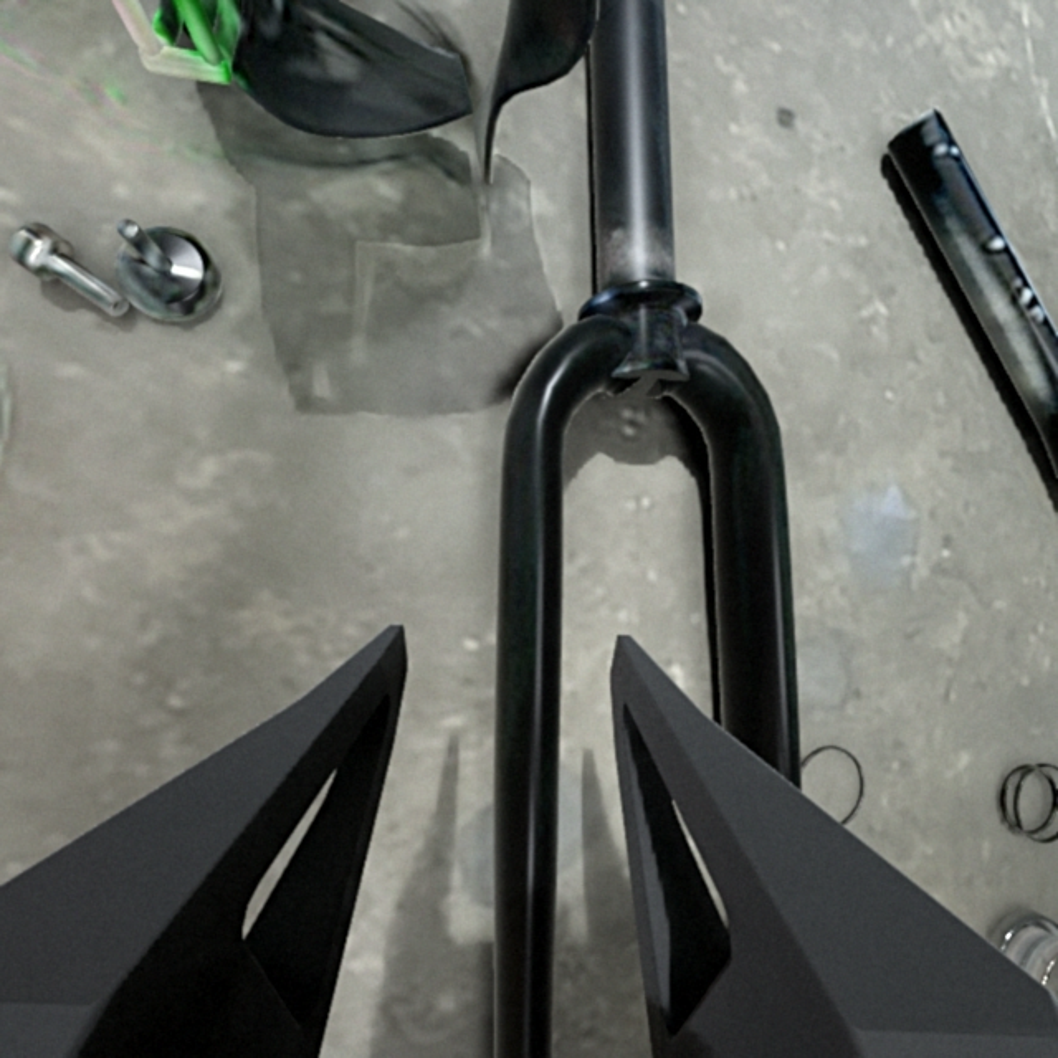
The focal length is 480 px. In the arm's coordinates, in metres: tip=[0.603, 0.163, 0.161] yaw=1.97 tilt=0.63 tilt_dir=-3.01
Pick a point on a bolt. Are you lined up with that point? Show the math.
Bolt: at (27, 243)
Spot straight below the gripper: (474, 608)
Error right in the image ~ -0.149 m
Error up in the image ~ 0.113 m
Image right, in the arm's axes = (cos(yaw), sin(yaw)) = (cos(1.97), sin(1.97)) = (-0.389, 0.921)
Image up, in the arm's axes = (-sin(yaw), cos(yaw)) = (-0.921, -0.389)
Move = error right * image right + error up * image up = -0.149 * (-0.389, 0.921) + 0.113 * (-0.921, -0.389) = (-0.046, -0.181) m
Goal = tip + move = (0.603, 0.163) + (-0.046, -0.181) = (0.557, -0.018) m
Distance to move = sqrt((-0.046)**2 + (-0.181)**2) = 0.187 m
Lined up (within 0.02 m)? 0.187 >= 0.02, so no
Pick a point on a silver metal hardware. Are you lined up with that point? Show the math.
Silver metal hardware: at (154, 257)
Spot straight below the gripper: (474, 608)
Error right in the image ~ -0.114 m
Error up in the image ~ 0.114 m
Image right, in the arm's axes = (cos(yaw), sin(yaw)) = (cos(1.97), sin(1.97)) = (-0.389, 0.921)
Image up, in the arm's axes = (-sin(yaw), cos(yaw)) = (-0.921, -0.389)
Move = error right * image right + error up * image up = -0.114 * (-0.389, 0.921) + 0.114 * (-0.921, -0.389) = (-0.061, -0.149) m
Goal = tip + move = (0.603, 0.163) + (-0.061, -0.149) = (0.542, 0.014) m
Distance to move = sqrt((-0.061)**2 + (-0.149)**2) = 0.161 m
Lined up (within 0.02 m)? 0.161 >= 0.02, so no
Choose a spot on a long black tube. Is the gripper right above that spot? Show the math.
Long black tube: at (967, 232)
Spot straight below the gripper: (474, 608)
Error right in the image ~ 0.223 m
Error up in the image ~ 0.186 m
Image right, in the arm's axes = (cos(yaw), sin(yaw)) = (cos(1.97), sin(1.97)) = (-0.389, 0.921)
Image up, in the arm's axes = (-sin(yaw), cos(yaw)) = (-0.921, -0.389)
Move = error right * image right + error up * image up = 0.223 * (-0.389, 0.921) + 0.186 * (-0.921, -0.389) = (-0.258, 0.133) m
Goal = tip + move = (0.603, 0.163) + (-0.258, 0.133) = (0.345, 0.296) m
Distance to move = sqrt((-0.258)**2 + 0.133**2) = 0.290 m
Lined up (within 0.02 m)? 0.290 >= 0.02, so no
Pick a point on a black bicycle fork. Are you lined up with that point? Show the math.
Black bicycle fork: at (619, 357)
Spot straight below the gripper: (474, 608)
Error right in the image ~ 0.041 m
Error up in the image ~ 0.092 m
Image right, in the arm's axes = (cos(yaw), sin(yaw)) = (cos(1.97), sin(1.97)) = (-0.389, 0.921)
Image up, in the arm's axes = (-sin(yaw), cos(yaw)) = (-0.921, -0.389)
Move = error right * image right + error up * image up = 0.041 * (-0.389, 0.921) + 0.092 * (-0.921, -0.389) = (-0.101, 0.002) m
Goal = tip + move = (0.603, 0.163) + (-0.101, 0.002) = (0.502, 0.165) m
Distance to move = sqrt((-0.101)**2 + 0.002**2) = 0.101 m
Lined up (within 0.02 m)? 0.101 >= 0.02, so no
